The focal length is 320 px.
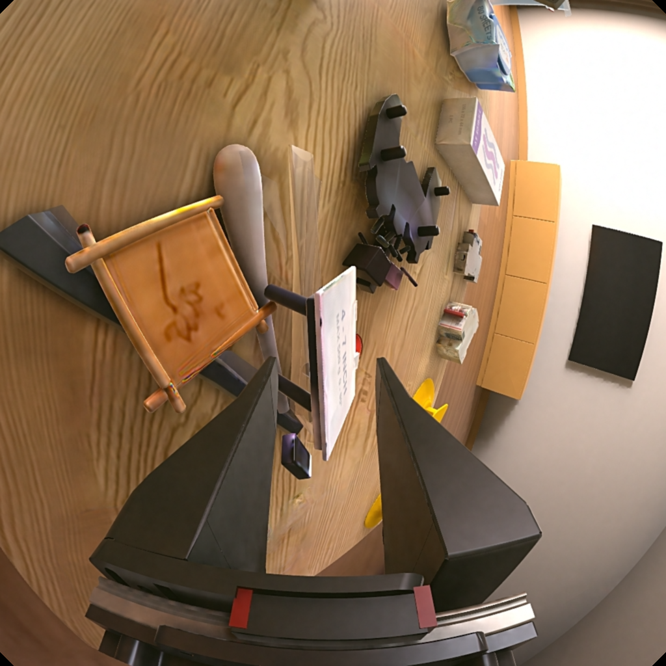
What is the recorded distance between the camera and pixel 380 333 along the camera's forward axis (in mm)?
309

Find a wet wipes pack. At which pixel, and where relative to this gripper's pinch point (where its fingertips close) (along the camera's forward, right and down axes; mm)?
[482,46], offset (132, 190, -381)

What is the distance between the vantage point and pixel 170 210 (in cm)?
13.5

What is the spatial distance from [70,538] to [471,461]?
0.719ft

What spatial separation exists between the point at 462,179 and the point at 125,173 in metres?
0.39

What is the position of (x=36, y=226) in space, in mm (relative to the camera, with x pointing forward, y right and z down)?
(81, -116, -41)

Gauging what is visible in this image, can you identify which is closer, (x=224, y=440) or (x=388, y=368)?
(x=224, y=440)

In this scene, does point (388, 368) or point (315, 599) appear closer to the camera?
point (315, 599)

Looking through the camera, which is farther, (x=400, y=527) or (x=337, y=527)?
(x=337, y=527)

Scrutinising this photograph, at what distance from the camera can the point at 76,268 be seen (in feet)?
0.28

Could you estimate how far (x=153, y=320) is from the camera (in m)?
0.12

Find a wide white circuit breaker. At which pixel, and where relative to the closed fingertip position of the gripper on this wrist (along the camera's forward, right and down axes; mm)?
(461, 321), offset (283, 174, -36)

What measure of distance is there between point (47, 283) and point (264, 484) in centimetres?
11.6

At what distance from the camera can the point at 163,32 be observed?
9.2cm

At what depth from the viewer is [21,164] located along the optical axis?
0.07m

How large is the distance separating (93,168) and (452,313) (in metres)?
0.41

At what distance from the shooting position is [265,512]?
93 millimetres

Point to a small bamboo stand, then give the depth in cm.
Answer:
[147,276], 11.3 cm

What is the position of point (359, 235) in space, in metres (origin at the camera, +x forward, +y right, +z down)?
(0.230, 0.020, -0.073)

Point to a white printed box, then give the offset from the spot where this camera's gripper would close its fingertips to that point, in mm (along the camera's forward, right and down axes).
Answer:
[337, 302], offset (45, 4, -37)

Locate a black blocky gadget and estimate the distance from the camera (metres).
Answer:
(365,256), 0.229 metres

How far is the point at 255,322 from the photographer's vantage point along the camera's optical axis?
6.34 inches
